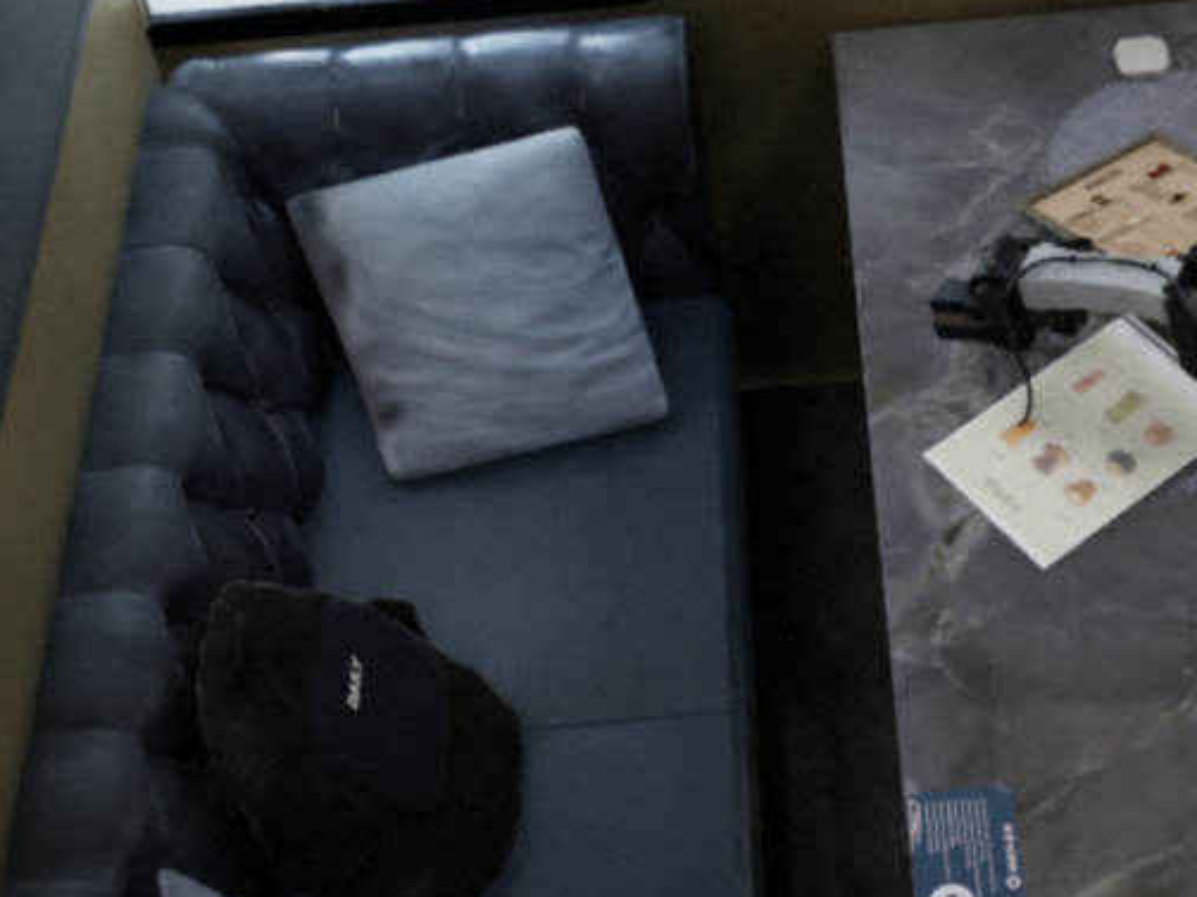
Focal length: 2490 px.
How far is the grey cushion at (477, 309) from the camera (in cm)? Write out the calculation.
Actual size ≈ 39.4 cm
Edge pixels: (440, 159), (514, 454)
Size in the image = √((514 - 440)² + (454 - 159)²) = 304 px
Depth = focal length · actual size / size in the image = 2490 · 39.4 / 304 = 322.7 cm
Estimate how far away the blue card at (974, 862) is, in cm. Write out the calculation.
Actual size ≈ 10.7 cm
Edge pixels: (914, 868), (1020, 858)
Size in the image = √((1020 - 914)² + (868 - 858)²) = 106 px
Depth = focal length · actual size / size in the image = 2490 · 10.7 / 106 = 251.3 cm
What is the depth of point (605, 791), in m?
2.916
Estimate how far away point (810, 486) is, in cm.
374.2
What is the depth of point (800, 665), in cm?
352.3
